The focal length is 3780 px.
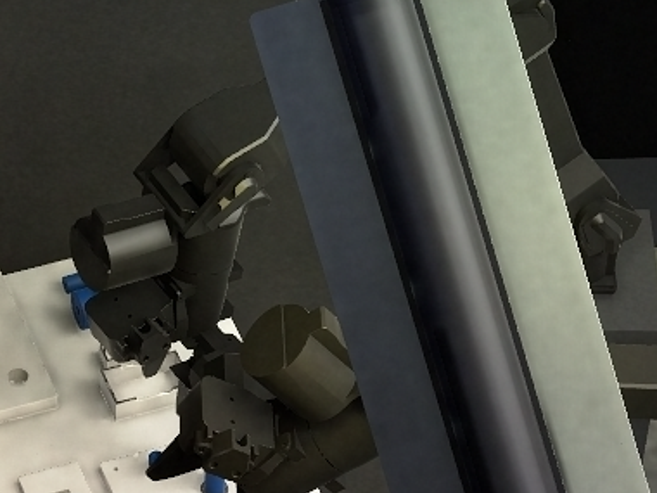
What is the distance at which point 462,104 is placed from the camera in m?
2.17

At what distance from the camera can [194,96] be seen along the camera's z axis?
3.30m

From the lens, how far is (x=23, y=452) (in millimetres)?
3002

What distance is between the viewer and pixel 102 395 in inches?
120.01

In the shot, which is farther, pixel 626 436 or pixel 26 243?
pixel 26 243

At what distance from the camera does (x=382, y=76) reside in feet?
6.99

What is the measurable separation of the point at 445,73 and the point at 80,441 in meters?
0.92

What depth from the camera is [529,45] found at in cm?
286.9

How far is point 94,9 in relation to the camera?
337.0 cm

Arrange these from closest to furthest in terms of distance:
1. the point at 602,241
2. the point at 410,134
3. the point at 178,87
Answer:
the point at 410,134 < the point at 602,241 < the point at 178,87

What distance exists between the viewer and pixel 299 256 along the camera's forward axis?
317.6 centimetres

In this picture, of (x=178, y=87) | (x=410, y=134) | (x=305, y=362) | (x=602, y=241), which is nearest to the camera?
(x=410, y=134)

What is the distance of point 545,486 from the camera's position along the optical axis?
7.073 ft

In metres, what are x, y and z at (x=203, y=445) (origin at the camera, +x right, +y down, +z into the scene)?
(-0.083, 0.132, 2.507)

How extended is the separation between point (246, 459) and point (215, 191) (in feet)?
1.10

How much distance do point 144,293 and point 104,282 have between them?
0.08 meters

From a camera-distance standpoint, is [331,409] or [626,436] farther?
[331,409]

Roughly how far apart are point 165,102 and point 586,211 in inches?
17.00

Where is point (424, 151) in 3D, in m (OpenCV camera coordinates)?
(0.054, -0.054, 2.134)

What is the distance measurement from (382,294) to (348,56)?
0.14m

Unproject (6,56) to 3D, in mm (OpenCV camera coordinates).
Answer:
(-284, -168, 3323)

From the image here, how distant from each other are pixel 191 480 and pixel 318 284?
0.827 ft
